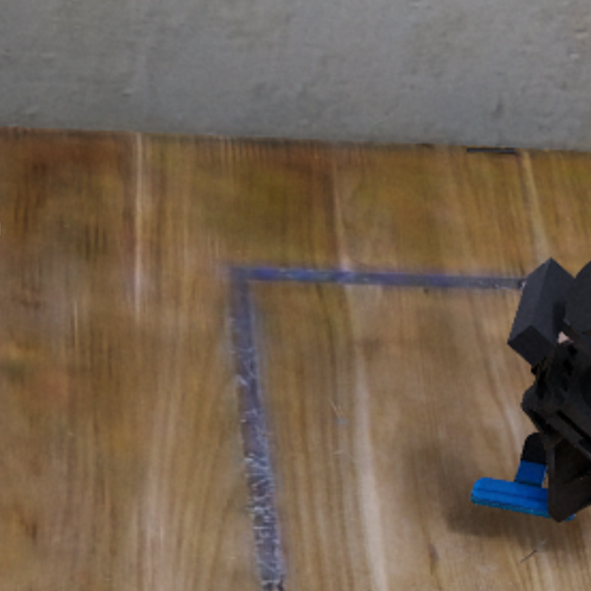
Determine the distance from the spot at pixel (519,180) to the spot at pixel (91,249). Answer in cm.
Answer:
About 41 centimetres apart.
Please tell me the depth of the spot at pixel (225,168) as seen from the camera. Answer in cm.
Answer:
The camera is 302 centimetres from the spot at pixel (225,168).
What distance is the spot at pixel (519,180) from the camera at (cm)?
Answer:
It's about 304 centimetres away.
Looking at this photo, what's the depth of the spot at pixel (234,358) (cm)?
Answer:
It's about 276 centimetres away.
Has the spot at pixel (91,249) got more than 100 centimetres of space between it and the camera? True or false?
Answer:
True
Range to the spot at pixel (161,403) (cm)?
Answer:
Its depth is about 270 centimetres.
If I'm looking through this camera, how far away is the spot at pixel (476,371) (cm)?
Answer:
It's roughly 278 centimetres from the lens.
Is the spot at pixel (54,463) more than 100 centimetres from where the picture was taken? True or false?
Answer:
True
